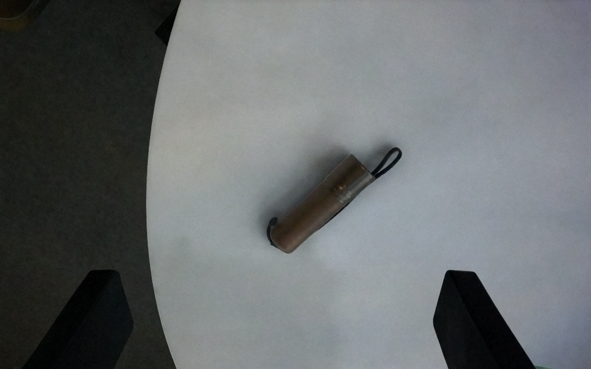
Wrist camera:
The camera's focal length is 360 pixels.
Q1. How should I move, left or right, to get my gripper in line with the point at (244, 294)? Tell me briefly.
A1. Left, I think.

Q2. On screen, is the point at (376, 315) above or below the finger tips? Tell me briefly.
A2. In the picture, the point at (376, 315) is below the finger tips.

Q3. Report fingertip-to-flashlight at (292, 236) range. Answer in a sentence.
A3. I'd put it at 0.165 m.

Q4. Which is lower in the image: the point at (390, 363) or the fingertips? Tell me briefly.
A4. In the image, the point at (390, 363) appears lower than the fingertips.

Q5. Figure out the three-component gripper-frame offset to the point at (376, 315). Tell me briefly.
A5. Estimate: 0.079 m right, 0.194 m down and 0.147 m forward.

